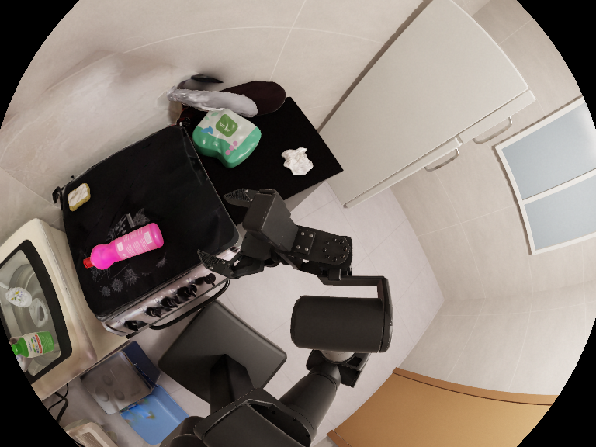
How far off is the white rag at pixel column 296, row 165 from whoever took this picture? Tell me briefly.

About 85.3 cm from the camera.

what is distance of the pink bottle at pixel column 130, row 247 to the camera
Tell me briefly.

Roughly 43.8 cm.

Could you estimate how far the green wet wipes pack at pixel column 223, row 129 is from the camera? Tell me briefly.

It's roughly 68.6 cm from the lens.

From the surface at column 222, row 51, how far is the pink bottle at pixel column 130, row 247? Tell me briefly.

I get 66.0 cm.

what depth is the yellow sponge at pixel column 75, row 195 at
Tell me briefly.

41.7 cm, roughly.

